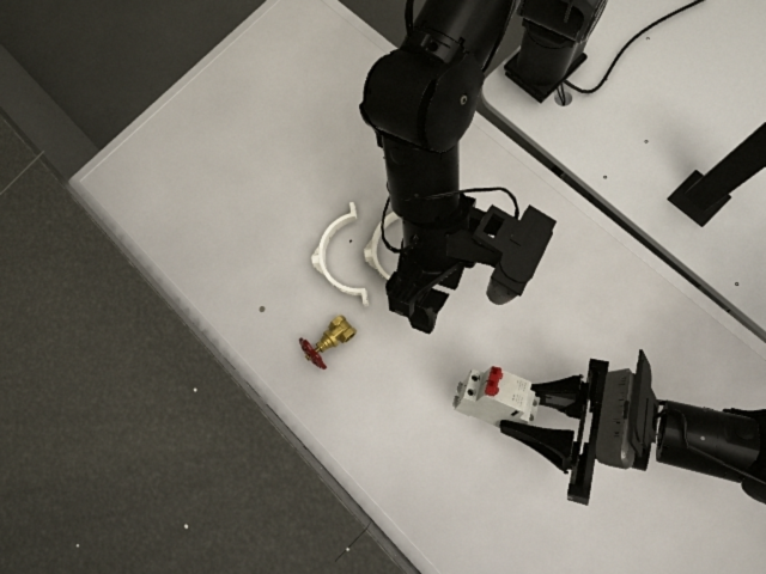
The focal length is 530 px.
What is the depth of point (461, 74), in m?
0.344
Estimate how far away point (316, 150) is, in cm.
79.3
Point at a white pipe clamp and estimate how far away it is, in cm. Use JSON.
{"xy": [330, 230], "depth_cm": 74.2}
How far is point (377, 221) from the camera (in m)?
0.759
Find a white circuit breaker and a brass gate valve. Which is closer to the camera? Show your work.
White circuit breaker: pixel (480, 398), depth ≈ 52.2 cm
Brass gate valve: pixel (344, 327), depth ≈ 70.4 cm
Depths: 52.2 < 70.4
Closer: white circuit breaker
